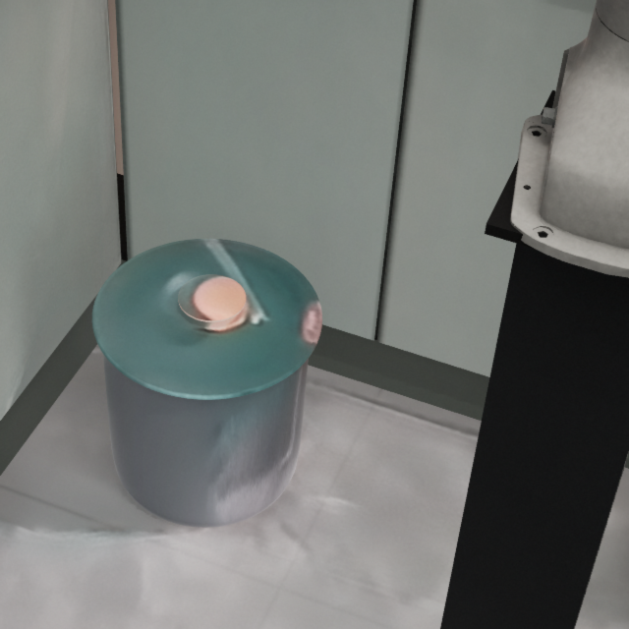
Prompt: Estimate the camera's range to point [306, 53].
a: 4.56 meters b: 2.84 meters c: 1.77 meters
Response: c: 1.77 meters

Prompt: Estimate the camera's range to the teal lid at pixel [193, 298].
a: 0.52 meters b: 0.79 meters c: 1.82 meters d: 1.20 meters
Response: c: 1.82 meters

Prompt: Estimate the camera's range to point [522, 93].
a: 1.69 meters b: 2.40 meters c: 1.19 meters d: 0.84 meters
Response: a: 1.69 meters

